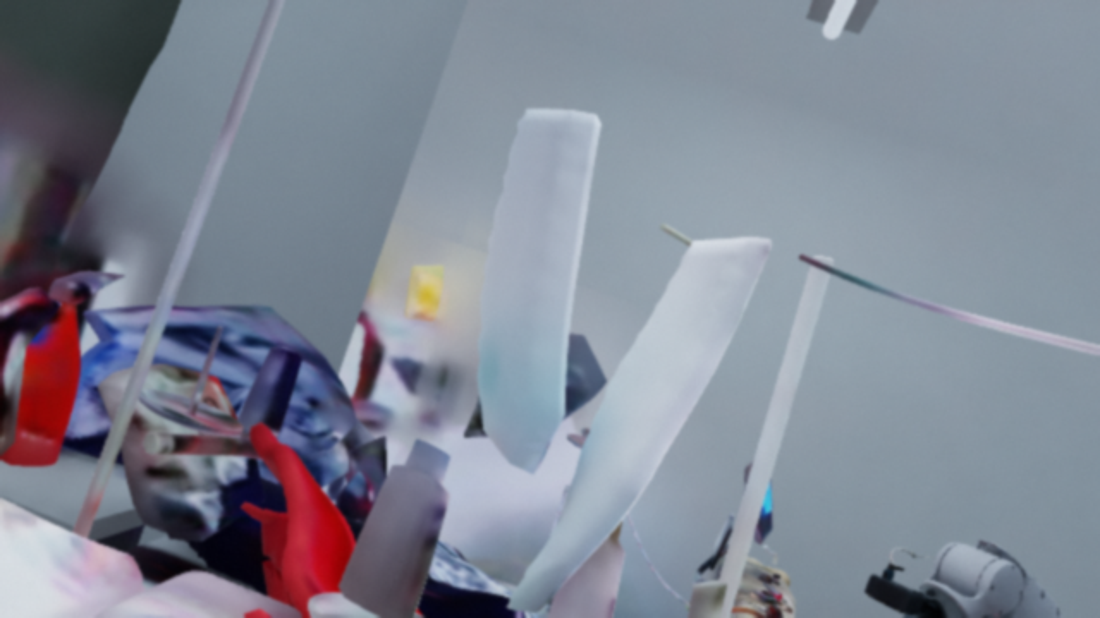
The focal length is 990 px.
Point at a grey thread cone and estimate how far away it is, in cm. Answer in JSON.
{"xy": [408, 517], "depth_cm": 62.7}
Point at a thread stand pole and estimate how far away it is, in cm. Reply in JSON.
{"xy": [721, 606], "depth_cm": 69.3}
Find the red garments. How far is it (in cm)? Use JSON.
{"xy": [305, 548], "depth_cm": 88.9}
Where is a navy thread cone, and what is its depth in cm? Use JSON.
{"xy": [274, 400], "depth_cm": 112.0}
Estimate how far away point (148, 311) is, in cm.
189.7
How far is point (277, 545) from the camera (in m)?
1.090
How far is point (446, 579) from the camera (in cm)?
149.8
